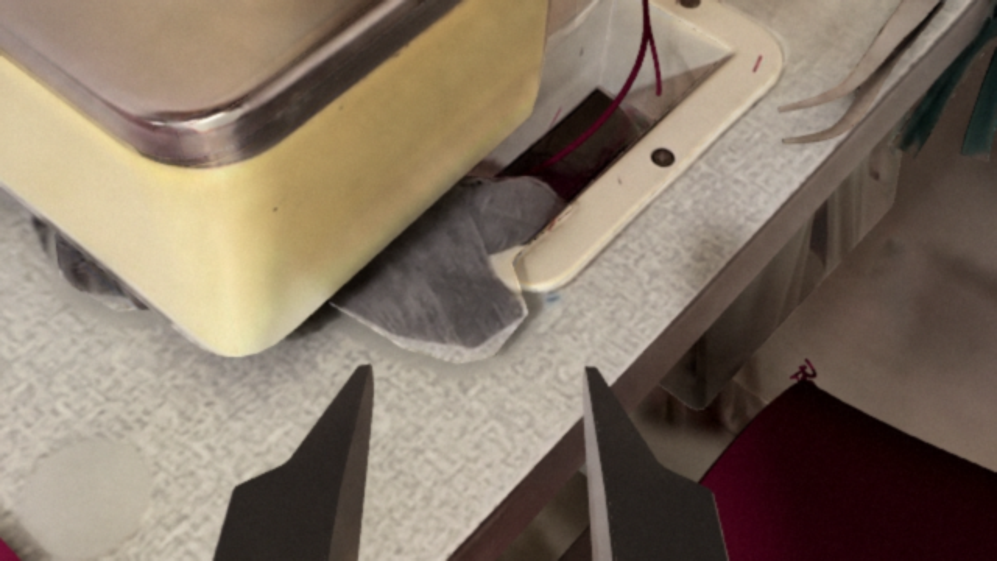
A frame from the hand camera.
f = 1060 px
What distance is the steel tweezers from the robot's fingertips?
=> Something like 206 mm.
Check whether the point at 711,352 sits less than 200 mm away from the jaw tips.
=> no
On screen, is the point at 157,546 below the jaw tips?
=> Yes.
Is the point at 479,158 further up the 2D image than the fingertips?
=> Yes.
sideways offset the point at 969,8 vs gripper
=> For the point at 969,8: 148 mm to the right.
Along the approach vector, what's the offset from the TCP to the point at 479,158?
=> 117 mm.
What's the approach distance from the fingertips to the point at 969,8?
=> Roughly 196 mm ahead of the tips.
